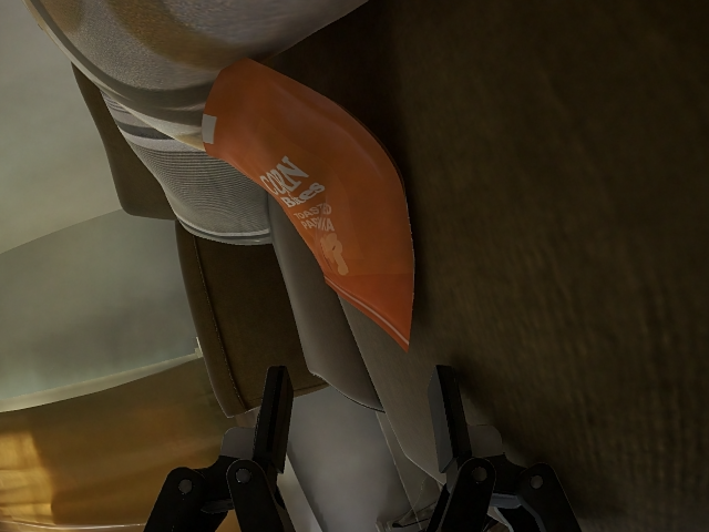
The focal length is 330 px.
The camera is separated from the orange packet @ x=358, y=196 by 12.4 centimetres.
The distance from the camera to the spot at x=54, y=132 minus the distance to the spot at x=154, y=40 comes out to 62.2 centimetres.
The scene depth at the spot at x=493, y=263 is 8.2 centimetres.
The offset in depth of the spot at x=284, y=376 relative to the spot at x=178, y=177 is -35.7 centimetres.
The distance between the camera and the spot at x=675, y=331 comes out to 3.7 centimetres.
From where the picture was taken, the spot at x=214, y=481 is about 8.0 centimetres away.
